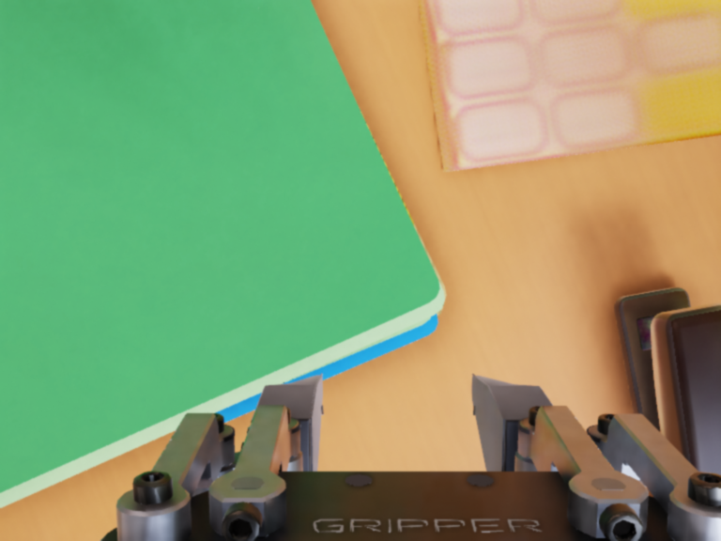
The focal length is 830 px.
wrist-cam gripper alignment to the point at (300, 153) (m): 0.034 left, 0.061 up
end effector tip to the blue folder seen at (352, 363) distance (m): 0.097
the point at (641, 299) offset from gripper (L/R) (m): 0.113 right
jaw alignment to the point at (189, 16) (m): 0.079 left, 0.115 up
the point at (189, 16) depth along approach from the fingertips (m): 0.122
forward gap from the fingertips along the gripper's axis to the point at (300, 153) (m): 0.114
